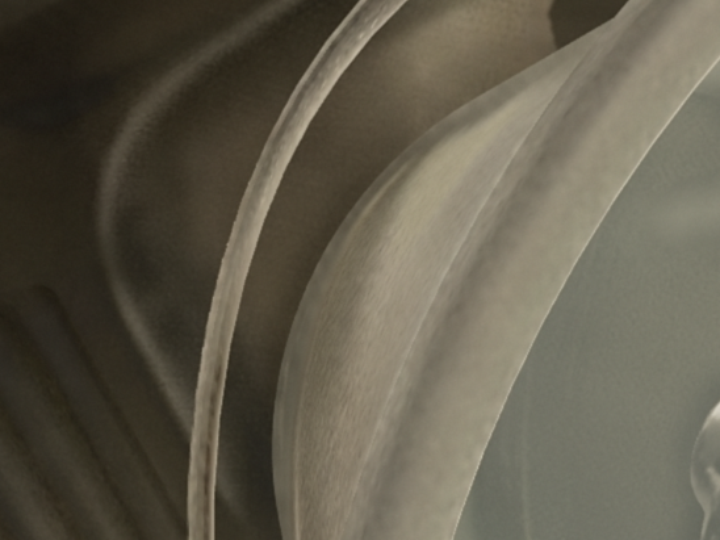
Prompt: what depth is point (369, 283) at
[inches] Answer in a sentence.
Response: Point (369, 283) appears at a camera distance of 9 inches.

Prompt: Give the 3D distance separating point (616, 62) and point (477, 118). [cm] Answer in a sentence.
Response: Point (616, 62) and point (477, 118) sit about 12 centimeters from each other.

